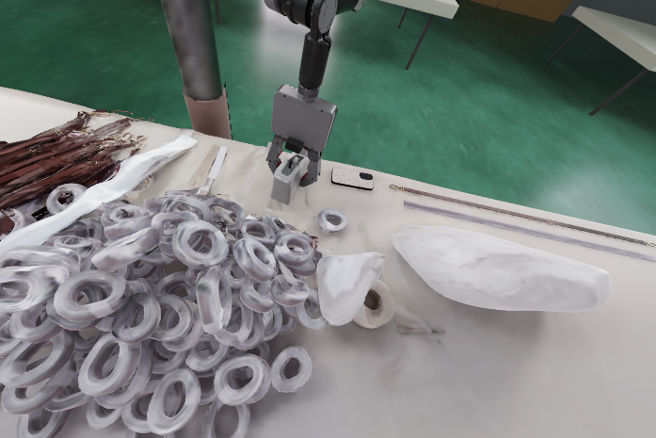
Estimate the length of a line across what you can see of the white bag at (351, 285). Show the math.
Actual size ~ 13.3 cm
Opposite edges: (349, 255), (354, 315)
Size in pixels = sqrt((354 - 349)**2 + (315 - 255)**2) = 60 px
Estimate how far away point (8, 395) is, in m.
0.38
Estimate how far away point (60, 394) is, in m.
0.43
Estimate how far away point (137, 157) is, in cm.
72.3
